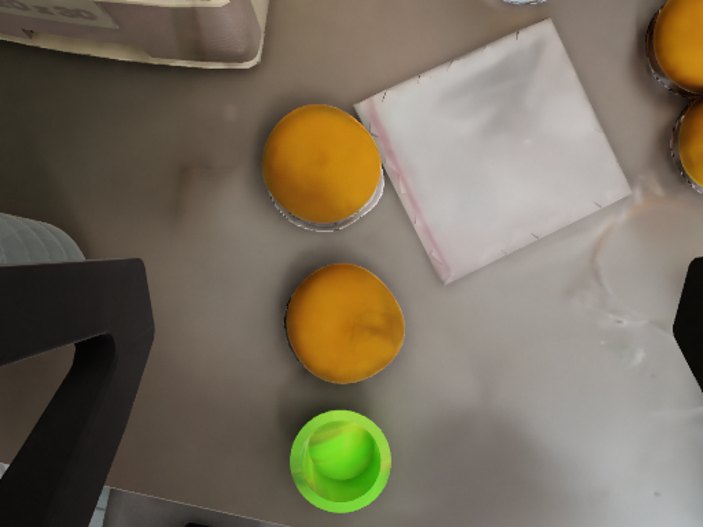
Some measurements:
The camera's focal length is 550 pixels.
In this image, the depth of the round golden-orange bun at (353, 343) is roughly 15 inches.
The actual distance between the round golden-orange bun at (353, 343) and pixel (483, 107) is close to 8 inches.
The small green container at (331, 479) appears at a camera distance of 16 inches.
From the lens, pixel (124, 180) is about 17 inches away.
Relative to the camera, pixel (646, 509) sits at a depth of 17 inches.
